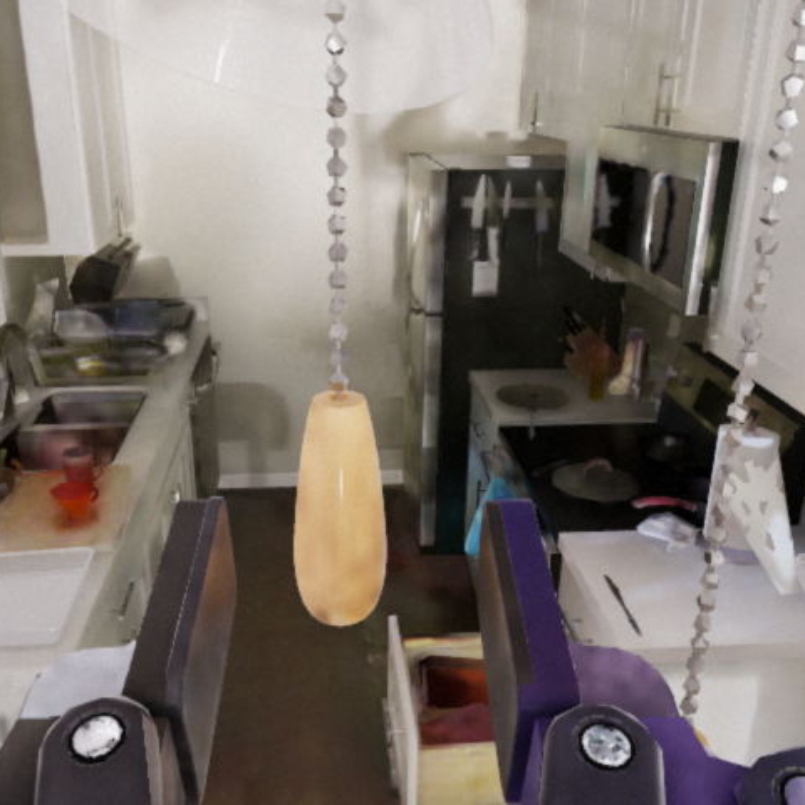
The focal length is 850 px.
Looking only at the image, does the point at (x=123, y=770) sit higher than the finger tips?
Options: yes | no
no
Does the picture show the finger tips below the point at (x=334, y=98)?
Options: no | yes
yes
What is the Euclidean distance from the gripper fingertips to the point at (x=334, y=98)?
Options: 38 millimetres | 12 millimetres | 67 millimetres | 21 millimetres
67 millimetres
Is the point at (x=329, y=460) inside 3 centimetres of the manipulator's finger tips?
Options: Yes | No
Yes
